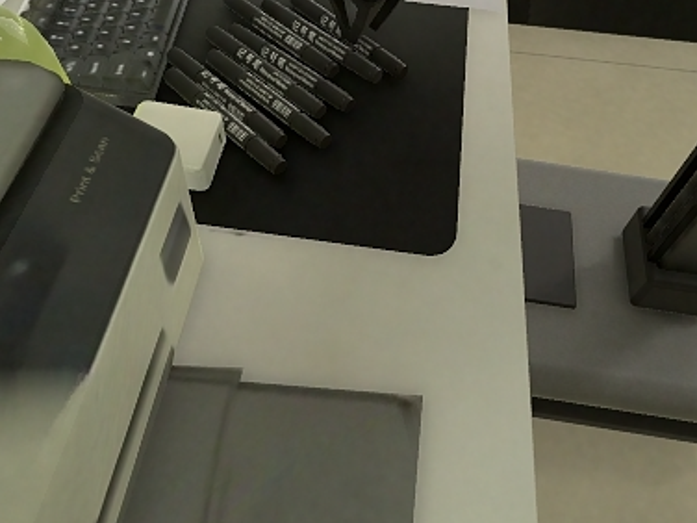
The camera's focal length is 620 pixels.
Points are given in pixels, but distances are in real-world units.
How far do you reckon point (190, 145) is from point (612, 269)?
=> 85.8 centimeters
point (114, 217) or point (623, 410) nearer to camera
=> point (114, 217)
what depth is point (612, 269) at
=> 107.6 centimeters
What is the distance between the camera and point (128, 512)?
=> 35.0 centimeters
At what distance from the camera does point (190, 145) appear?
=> 44.7 centimeters
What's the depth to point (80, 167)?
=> 29.8 centimeters
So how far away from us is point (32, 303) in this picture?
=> 26.7 centimeters
